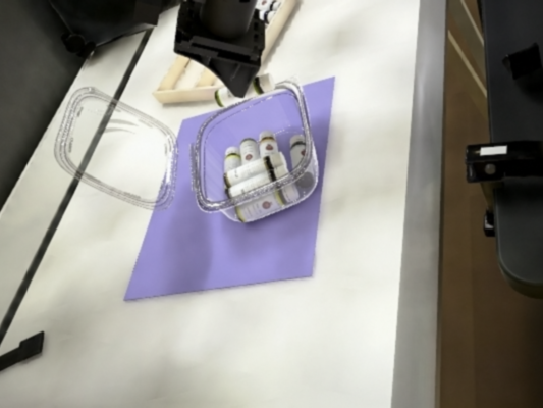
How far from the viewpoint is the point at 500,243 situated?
19.88 inches

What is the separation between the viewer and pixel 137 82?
3.609 feet

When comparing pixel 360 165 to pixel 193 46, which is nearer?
pixel 193 46

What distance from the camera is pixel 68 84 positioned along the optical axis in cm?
125.3

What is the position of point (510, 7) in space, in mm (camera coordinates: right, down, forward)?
(271, -222, 674)

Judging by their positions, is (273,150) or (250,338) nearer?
(250,338)

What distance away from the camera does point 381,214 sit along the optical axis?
25.53 inches

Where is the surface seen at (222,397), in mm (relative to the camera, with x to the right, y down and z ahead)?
(-49, 194, 598)

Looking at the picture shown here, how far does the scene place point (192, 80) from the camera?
101.0 cm

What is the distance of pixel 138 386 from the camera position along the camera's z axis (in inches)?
25.85

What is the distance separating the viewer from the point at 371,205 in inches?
26.11

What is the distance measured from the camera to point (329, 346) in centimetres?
57.8

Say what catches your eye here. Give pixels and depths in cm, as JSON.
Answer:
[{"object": "clear plastic container", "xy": [90, 142], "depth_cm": 69.4}, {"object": "white bottle", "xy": [222, 98], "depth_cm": 76.9}]

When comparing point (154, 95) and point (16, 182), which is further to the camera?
point (16, 182)

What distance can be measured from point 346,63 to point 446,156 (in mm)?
855

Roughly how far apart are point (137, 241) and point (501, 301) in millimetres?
851

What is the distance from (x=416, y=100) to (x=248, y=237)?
0.874 feet

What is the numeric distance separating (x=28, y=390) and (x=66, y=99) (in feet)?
2.111
